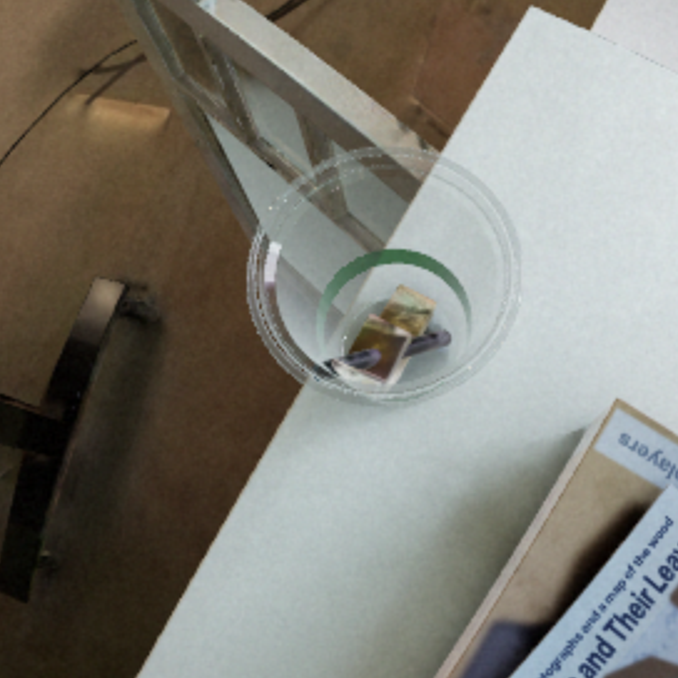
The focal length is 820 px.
Can you tell how far point [21, 477] is from the camera? I need it in inches. Answer: 53.5
Can you tell how far point [367, 664] is from the camera? I need it in inches. Answer: 13.8
Can you tell how far the clear plastic cup at pixel [327, 230] is from the camera? I need it in inches. Answer: 12.7
Can you tell how far point [557, 103] is from the camera? I need it in inches. Answer: 16.4
